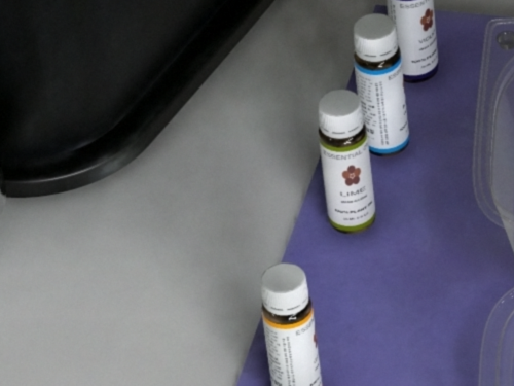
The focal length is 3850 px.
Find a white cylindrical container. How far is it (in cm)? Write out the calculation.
Location: (285, 351)
Edges: (266, 346), (316, 340)
Size in the image = sqrt((316 - 266)**2 + (346 - 340)**2) = 50 px
True size ~ 2.3 cm
Distance from the camera = focal length * true size / size in the image = 3850 * 2.3 / 50 = 177.1 cm
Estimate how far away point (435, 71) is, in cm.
198.5
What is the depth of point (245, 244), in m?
1.911
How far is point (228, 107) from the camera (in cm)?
199.1
